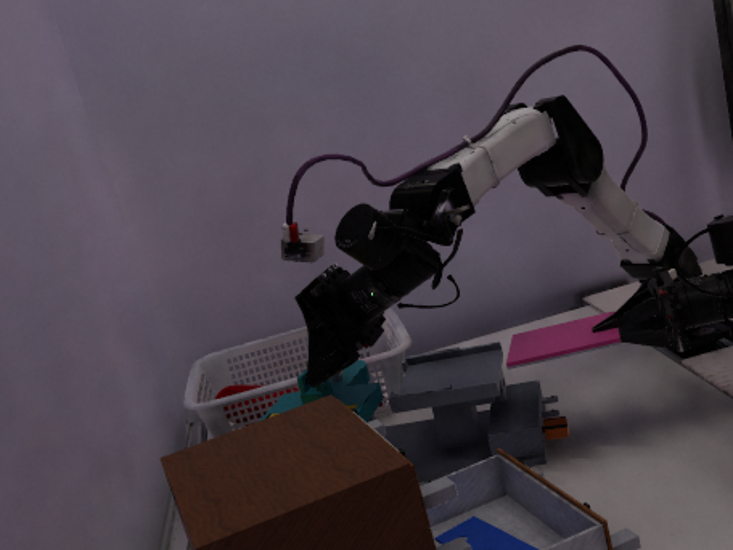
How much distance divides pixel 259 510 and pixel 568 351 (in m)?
0.461

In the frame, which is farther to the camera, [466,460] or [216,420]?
[216,420]

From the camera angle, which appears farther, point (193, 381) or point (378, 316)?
point (193, 381)

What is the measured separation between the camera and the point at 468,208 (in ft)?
3.397

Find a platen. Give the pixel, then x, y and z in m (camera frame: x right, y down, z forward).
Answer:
(542, 346), at (0.207, 0.085, 1.099)

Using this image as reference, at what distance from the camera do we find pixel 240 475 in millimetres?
809

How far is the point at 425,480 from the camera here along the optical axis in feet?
3.808

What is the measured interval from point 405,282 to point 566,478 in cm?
30.4

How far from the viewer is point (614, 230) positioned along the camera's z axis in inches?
50.69

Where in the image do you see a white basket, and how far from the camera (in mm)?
(200, 385), 1485 mm

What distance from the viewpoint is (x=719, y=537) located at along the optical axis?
89.7cm

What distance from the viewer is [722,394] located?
3.905ft

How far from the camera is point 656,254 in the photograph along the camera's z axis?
1319 mm

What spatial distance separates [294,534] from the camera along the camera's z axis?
72.3cm

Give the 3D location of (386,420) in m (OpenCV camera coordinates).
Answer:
(0.030, 0.218, 1.385)

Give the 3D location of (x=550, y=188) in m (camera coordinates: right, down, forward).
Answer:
(0.244, -0.114, 1.242)

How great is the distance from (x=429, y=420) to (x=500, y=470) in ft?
1.013

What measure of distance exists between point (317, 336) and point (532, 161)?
37.9 cm

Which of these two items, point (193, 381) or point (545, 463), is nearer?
point (545, 463)
